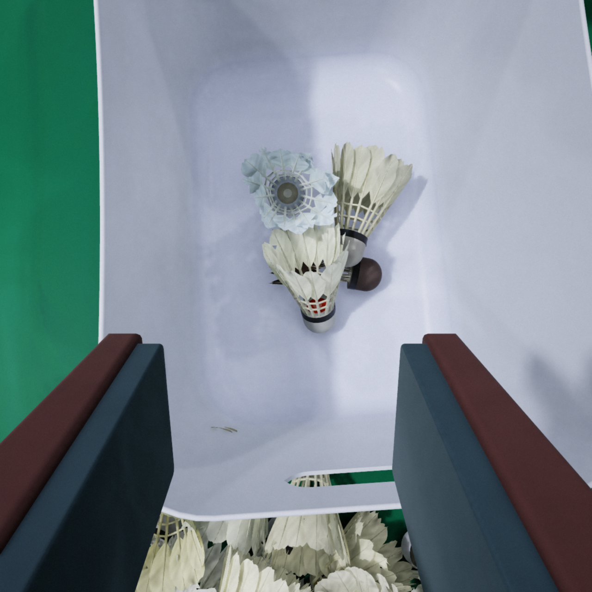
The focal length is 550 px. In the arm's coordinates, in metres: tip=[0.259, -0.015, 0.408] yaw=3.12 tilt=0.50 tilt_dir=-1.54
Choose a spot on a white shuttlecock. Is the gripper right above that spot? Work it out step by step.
White shuttlecock: pixel (288, 185)
Where the gripper would land: (307, 387)
Gap right in the image ≈ -0.014 m
Gap up in the image ≈ 0.155 m
Image right, in the arm's axes = (cos(yaw), sin(yaw)) = (cos(3.12), sin(3.12)) = (-1.000, 0.022)
Image up, in the arm's axes = (-sin(yaw), cos(yaw)) = (-0.022, -1.000)
Move = gap right × image right + gap up × image up = -0.014 × (-1.000, 0.022) + 0.155 × (-0.022, -1.000) = (0.011, -0.155) m
New position = tip + move = (0.259, -0.015) + (0.011, -0.155) = (0.270, -0.170) m
Length of the move = √(0.011² + (-0.155)²) = 0.155 m
Lined up (within 0.02 m)? 0.155 ≥ 0.02, so no
